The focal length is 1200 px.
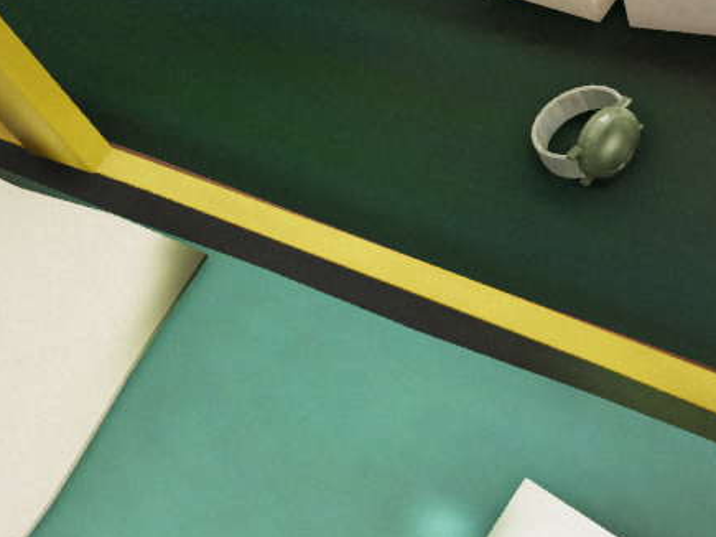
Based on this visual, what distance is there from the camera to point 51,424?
0.835 m

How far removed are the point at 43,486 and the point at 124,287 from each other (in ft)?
0.507

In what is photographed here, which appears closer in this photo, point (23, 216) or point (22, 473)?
point (22, 473)

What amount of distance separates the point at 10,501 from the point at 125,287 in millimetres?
170

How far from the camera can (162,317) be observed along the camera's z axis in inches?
33.49

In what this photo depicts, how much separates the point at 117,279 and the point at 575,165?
34.4 centimetres

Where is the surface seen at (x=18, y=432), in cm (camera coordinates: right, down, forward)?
(-23.7, 11.5, 84.2)

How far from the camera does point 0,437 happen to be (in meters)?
0.845

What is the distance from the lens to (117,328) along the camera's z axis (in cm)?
85.9

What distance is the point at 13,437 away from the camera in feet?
2.760

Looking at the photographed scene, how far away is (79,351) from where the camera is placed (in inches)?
33.89

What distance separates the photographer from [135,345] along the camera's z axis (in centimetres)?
84.6

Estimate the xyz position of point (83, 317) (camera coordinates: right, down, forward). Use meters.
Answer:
(-0.200, 0.035, 0.877)

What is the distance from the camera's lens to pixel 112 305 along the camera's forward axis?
87.2 centimetres

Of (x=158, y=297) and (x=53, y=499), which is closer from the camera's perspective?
(x=53, y=499)

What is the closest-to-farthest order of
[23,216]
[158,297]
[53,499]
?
[53,499] → [158,297] → [23,216]

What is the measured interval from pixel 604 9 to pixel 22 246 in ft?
1.563
